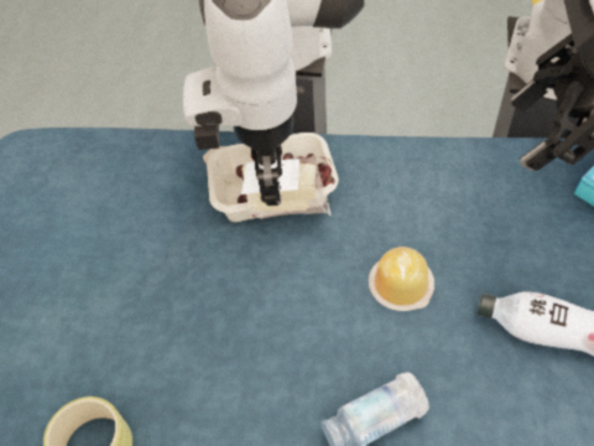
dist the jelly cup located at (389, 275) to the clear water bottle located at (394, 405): 180 millimetres.
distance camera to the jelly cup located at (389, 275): 882 millimetres.
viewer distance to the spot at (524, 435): 793 millimetres.
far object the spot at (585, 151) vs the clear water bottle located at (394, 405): The clear water bottle located at (394, 405).
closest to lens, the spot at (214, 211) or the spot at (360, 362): The spot at (360, 362).
